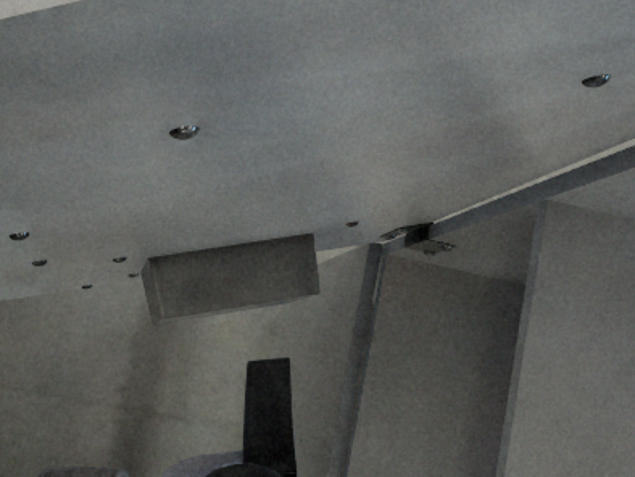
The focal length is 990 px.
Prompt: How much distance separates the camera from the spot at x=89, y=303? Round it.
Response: approximately 0.97 meters

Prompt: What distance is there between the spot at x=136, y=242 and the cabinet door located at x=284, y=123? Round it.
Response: approximately 0.20 meters

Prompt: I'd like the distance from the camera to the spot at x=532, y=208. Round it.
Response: approximately 0.45 meters

